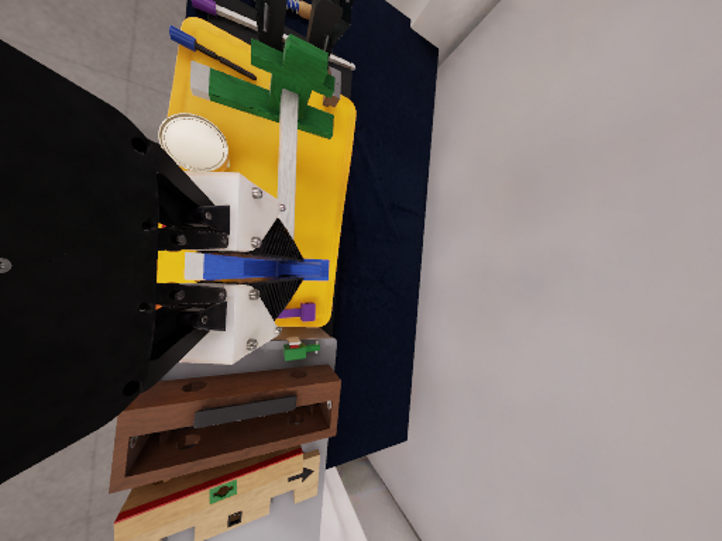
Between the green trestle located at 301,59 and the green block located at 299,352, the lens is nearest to the green trestle.
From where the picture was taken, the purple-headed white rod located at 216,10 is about 40.9 cm away.
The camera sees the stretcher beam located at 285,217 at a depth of 26.1 cm.
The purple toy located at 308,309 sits 37.1 cm from the camera.
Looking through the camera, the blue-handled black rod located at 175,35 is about 29.1 cm away.
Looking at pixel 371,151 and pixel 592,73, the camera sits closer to pixel 592,73.
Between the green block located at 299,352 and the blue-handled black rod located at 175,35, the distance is 47.7 cm.
